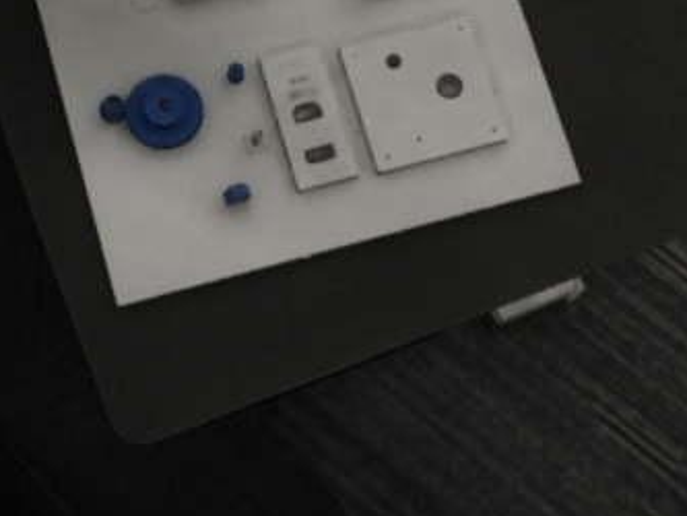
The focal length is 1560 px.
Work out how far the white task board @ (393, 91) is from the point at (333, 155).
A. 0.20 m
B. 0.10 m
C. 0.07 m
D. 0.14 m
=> C
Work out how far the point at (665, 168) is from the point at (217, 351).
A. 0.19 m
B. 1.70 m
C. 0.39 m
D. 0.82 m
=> C
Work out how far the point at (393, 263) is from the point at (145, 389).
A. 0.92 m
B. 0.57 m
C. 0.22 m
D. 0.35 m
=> C
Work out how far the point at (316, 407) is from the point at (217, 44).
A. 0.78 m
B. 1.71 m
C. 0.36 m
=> A
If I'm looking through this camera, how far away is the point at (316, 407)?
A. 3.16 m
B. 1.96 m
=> B
